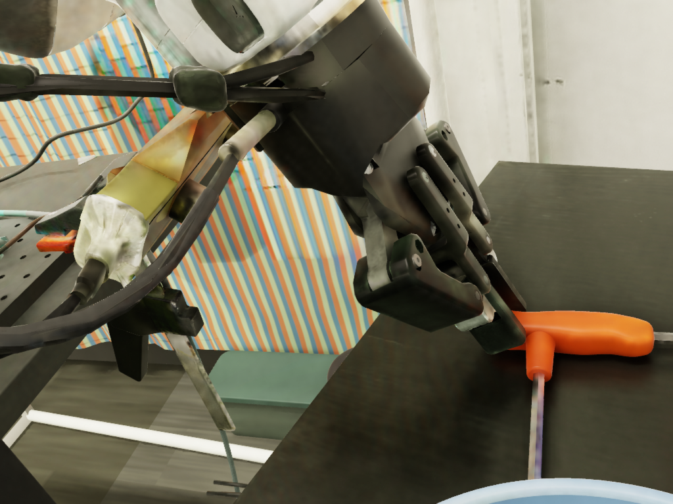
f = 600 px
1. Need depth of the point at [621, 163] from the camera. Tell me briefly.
Around 125.8 cm.
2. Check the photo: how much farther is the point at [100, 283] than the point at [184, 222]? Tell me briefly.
Just about 6.1 cm.
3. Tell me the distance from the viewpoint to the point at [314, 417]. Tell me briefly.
Approximately 30.2 cm.
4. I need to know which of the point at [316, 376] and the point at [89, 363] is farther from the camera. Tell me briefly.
the point at [89, 363]
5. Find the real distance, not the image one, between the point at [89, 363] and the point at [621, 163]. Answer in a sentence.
It's about 172.9 cm.
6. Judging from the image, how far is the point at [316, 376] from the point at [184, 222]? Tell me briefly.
About 135.4 cm.
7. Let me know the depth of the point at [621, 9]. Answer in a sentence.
It's roughly 109.1 cm from the lens.
